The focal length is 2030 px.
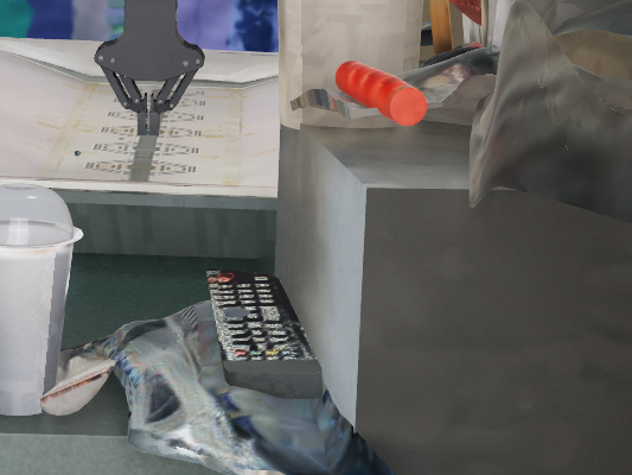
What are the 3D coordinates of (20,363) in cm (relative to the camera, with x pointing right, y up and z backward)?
(-16.4, -7.0, -112.8)

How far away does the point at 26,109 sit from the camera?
187.7cm

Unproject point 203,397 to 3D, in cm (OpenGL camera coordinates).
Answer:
(-6.0, -8.5, -107.8)

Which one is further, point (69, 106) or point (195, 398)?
point (69, 106)

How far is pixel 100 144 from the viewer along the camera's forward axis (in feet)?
5.862

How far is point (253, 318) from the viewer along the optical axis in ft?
3.779

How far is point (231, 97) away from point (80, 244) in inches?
23.14

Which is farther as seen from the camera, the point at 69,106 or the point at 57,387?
the point at 69,106

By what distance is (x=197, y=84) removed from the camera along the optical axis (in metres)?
2.139

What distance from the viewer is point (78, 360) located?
3.969 feet

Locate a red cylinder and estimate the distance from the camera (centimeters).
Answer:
[413, 102], 101.5 centimeters

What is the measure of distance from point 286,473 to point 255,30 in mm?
1381

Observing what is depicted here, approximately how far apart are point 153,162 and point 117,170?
4.9cm

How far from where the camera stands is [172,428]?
3.481 feet

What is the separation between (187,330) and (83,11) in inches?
48.00

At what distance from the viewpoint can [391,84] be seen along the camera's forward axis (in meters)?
1.024

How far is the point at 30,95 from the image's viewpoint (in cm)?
194.7

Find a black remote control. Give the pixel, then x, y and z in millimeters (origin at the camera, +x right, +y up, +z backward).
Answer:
[268, 355], at (-26, -64, -1097)

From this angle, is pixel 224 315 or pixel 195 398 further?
pixel 224 315
